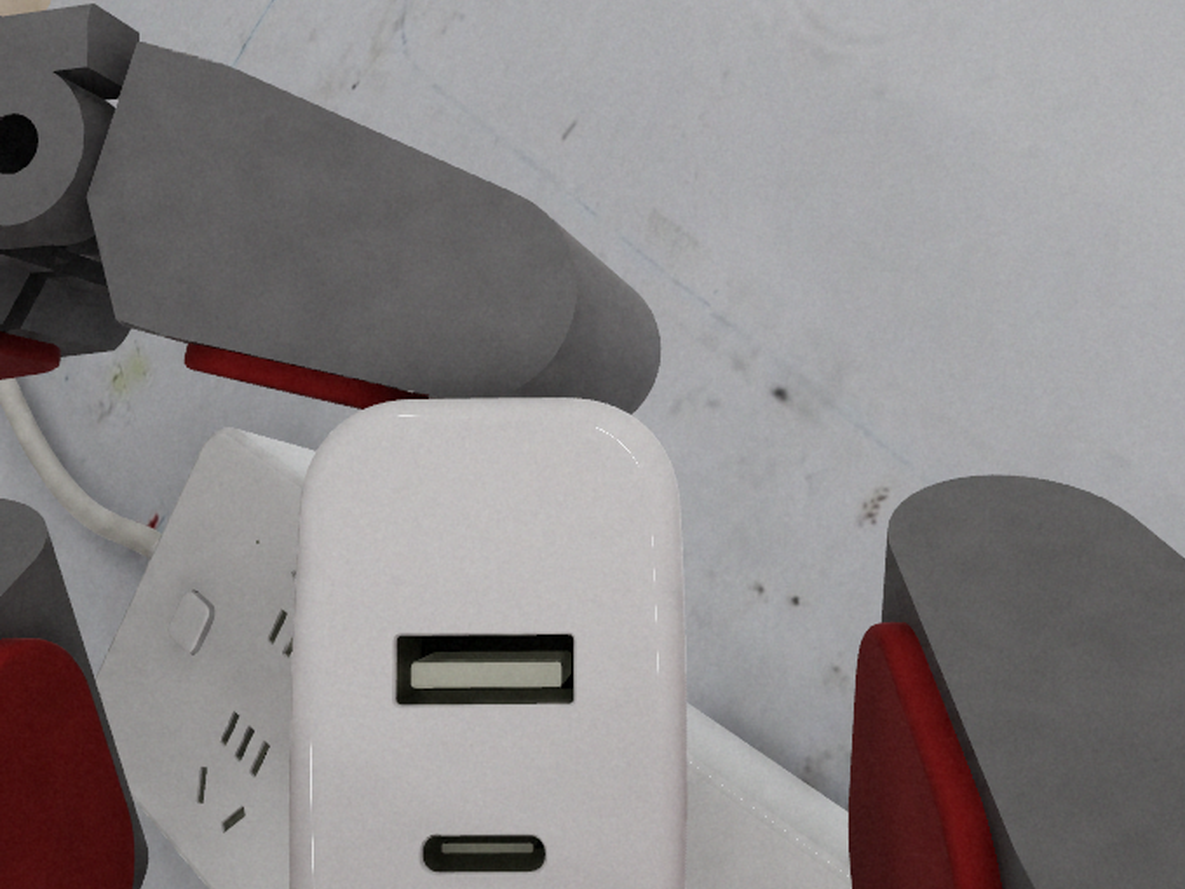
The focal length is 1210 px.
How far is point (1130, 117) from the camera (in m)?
0.217
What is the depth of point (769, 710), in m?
0.230
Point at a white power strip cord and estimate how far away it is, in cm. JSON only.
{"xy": [79, 497], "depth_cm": 35.7}
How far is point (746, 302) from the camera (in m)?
0.254
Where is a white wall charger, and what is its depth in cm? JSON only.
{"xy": [441, 536], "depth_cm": 8.7}
